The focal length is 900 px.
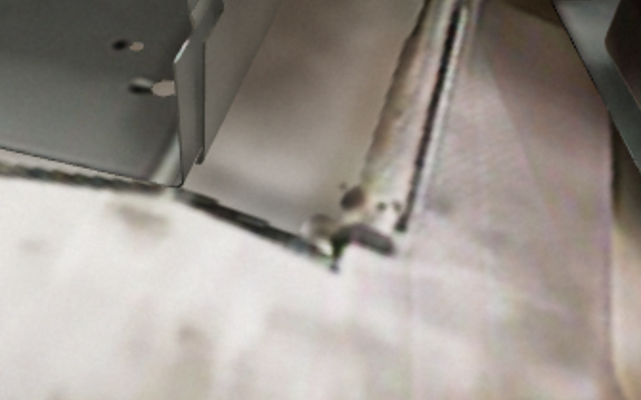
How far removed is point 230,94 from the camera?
0.276m

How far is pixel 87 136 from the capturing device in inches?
10.56

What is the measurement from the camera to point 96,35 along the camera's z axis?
30.2 cm

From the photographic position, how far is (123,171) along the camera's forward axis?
0.259 m

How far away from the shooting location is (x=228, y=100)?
0.903 ft

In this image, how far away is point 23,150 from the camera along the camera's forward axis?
0.263 meters

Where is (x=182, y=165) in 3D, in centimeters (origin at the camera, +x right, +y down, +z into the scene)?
(-3.9, -1.0, 24.9)

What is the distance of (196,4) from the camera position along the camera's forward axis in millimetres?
232

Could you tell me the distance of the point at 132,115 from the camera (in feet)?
0.905

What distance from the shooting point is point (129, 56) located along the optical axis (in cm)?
29.5
